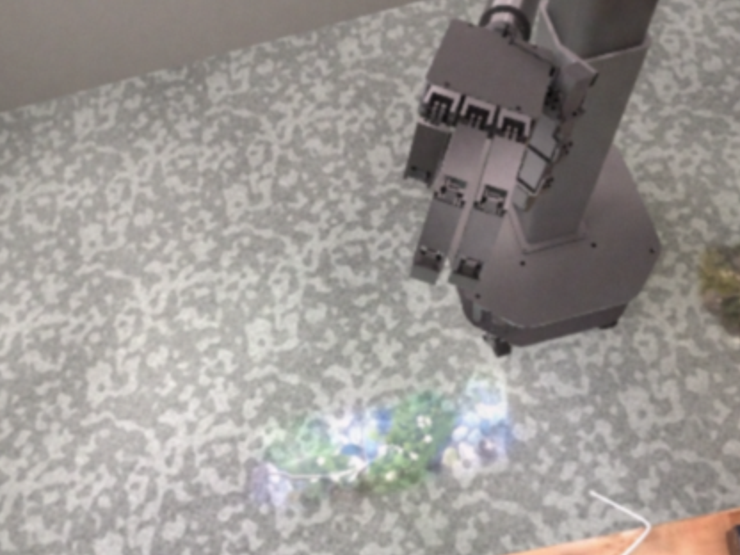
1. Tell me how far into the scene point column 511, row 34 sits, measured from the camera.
approximately 494 mm
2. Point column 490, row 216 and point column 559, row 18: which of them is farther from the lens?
point column 559, row 18
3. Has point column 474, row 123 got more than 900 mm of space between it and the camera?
no
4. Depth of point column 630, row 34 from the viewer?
approximately 821 mm
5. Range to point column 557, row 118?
approximately 481 mm
